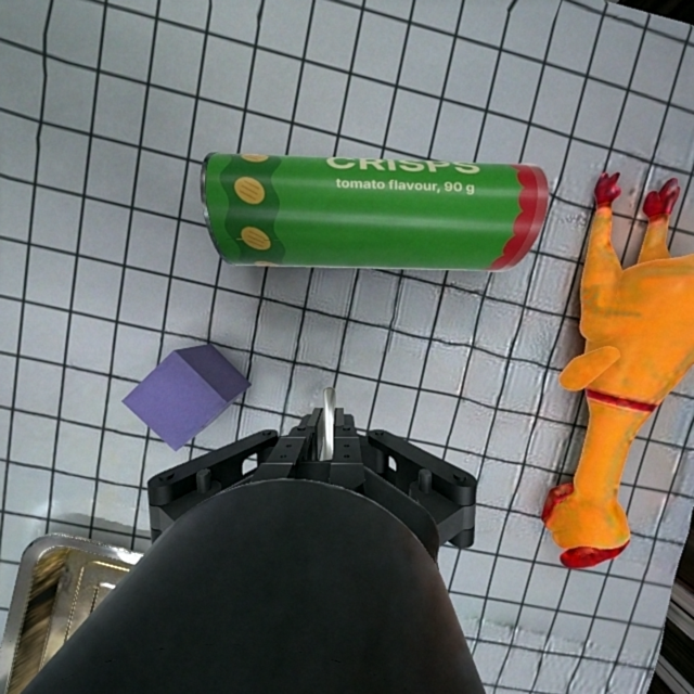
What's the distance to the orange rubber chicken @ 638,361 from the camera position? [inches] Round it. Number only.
7

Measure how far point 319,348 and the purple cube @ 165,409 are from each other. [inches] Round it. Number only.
5

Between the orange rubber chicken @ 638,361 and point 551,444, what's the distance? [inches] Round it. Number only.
4

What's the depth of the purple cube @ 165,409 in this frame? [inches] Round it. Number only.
7

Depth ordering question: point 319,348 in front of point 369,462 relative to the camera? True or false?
false

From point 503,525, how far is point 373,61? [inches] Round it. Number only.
17

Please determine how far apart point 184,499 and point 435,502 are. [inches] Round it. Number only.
4

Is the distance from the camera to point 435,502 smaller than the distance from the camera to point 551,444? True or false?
true

